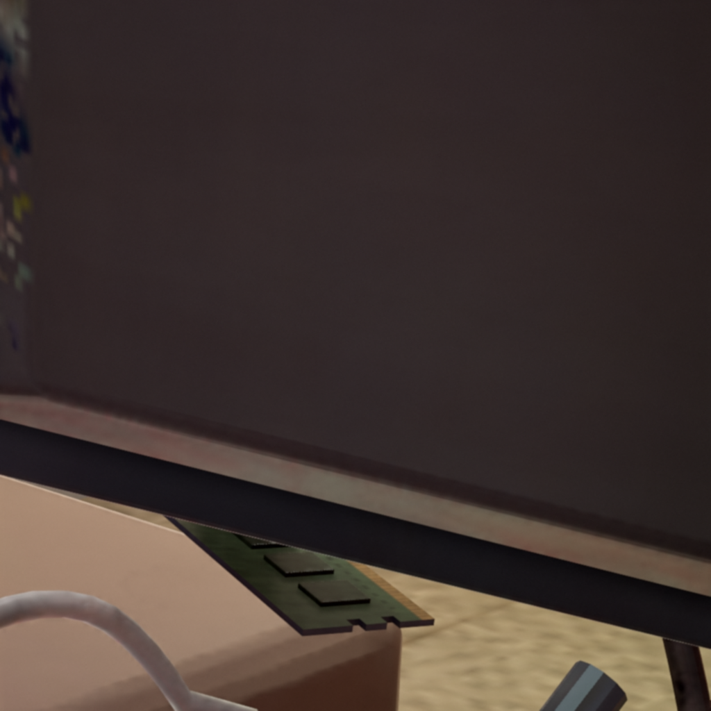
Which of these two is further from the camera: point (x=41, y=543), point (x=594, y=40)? point (x=41, y=543)
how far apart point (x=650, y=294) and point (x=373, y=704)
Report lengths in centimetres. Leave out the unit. 157.6
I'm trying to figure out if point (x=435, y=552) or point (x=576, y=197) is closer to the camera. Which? point (x=576, y=197)
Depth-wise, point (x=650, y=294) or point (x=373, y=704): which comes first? point (x=650, y=294)
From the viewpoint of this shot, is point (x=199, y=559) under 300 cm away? yes
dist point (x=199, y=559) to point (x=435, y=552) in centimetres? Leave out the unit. 155.8
